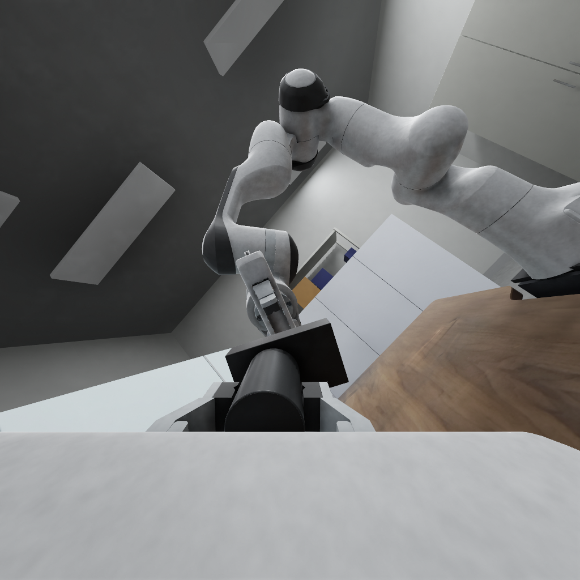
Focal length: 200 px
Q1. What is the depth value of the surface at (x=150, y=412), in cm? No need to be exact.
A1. 38 centimeters.

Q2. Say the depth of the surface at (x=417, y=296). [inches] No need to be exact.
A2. 50 inches.

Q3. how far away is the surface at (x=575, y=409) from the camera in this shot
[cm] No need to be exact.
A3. 20 centimeters.

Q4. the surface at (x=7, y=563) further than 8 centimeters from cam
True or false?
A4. False.

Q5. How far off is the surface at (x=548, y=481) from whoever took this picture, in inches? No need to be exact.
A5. 2 inches.

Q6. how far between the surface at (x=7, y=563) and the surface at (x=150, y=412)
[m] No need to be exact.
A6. 0.45 meters.

